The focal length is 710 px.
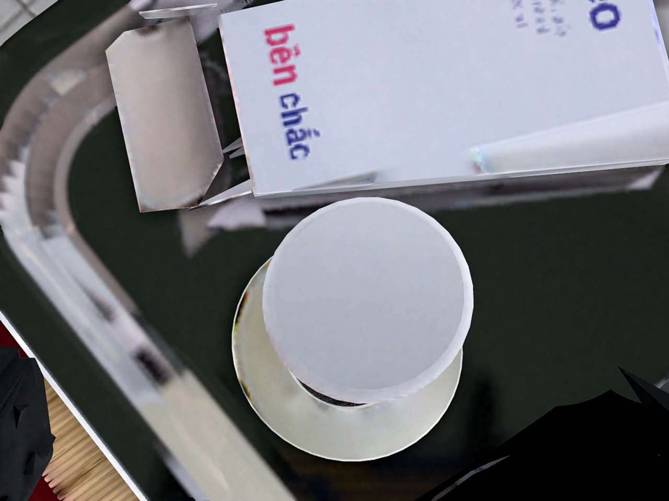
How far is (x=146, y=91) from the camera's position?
15.1cm

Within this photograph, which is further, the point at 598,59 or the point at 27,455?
the point at 598,59

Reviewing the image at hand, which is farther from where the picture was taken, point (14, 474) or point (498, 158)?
point (498, 158)

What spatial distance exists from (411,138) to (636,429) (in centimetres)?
14.3

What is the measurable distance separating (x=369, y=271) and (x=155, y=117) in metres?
0.097

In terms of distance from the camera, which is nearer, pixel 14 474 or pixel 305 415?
pixel 14 474

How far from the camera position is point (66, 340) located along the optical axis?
0.149 metres

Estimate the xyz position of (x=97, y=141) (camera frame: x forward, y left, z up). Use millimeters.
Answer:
(173, 58, 27)

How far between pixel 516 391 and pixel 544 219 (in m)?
0.041

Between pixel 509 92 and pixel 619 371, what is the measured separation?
0.225ft

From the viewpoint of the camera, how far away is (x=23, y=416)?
0.264 feet

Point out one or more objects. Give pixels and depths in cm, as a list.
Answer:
- white glue carton [342, 93]: 15.5 cm

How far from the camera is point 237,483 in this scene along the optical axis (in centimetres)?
15.2

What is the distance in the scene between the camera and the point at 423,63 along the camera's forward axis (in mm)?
157

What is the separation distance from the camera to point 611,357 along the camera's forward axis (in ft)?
0.535

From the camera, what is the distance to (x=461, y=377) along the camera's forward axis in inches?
6.39

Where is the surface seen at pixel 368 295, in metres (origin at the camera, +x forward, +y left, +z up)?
(0.070, -0.003, -0.004)

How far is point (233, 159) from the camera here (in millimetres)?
172
